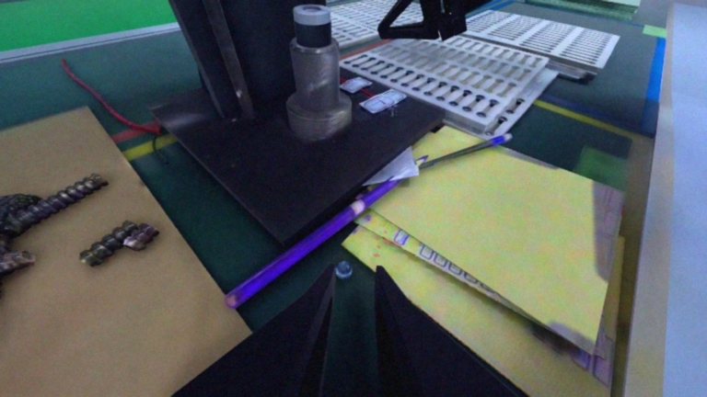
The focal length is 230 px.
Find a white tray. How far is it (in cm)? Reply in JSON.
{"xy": [492, 68], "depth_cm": 31.6}
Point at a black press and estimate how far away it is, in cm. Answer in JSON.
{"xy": [304, 164], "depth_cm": 18.4}
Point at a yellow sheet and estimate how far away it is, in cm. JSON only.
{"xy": [549, 253], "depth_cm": 14.3}
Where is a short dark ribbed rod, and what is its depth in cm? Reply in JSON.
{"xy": [95, 254], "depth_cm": 13.7}
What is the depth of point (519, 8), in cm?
62.0
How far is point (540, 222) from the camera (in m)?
0.158
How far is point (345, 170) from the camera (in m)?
0.181
